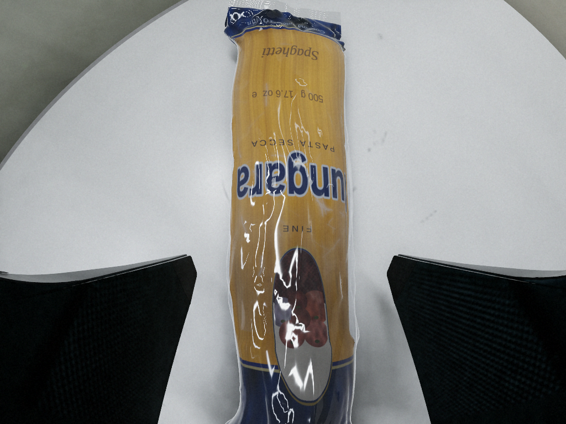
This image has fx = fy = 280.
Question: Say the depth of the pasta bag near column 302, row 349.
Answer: 3.8 inches

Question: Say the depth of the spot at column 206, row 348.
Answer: 5.1 inches

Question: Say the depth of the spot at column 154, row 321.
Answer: 2.7 inches

